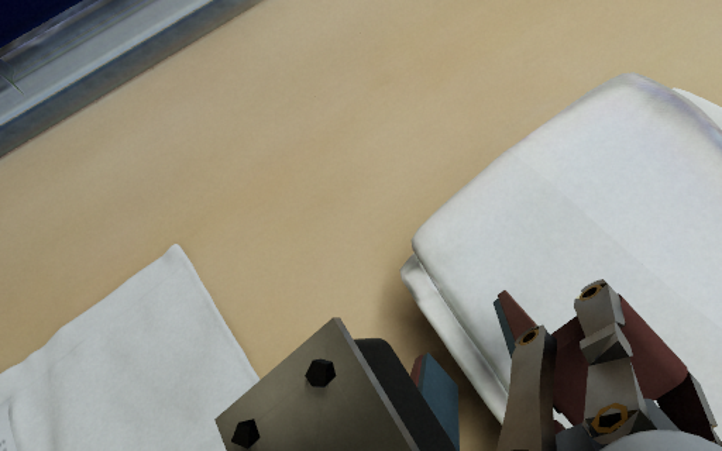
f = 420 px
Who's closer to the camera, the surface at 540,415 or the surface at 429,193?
surface at 540,415
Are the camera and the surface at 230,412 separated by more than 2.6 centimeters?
Yes
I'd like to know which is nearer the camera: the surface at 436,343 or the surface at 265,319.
surface at 436,343
